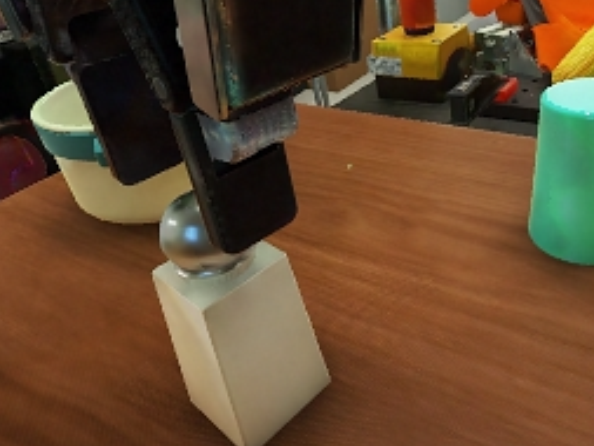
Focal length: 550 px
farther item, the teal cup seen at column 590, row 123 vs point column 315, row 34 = the teal cup seen at column 590, row 123
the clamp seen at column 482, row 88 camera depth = 41.6 centimeters
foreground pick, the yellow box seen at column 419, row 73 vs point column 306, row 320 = point column 306, row 320
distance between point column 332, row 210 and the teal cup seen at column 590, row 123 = 14.0 centimeters
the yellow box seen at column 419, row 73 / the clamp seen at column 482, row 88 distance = 8.5 centimeters
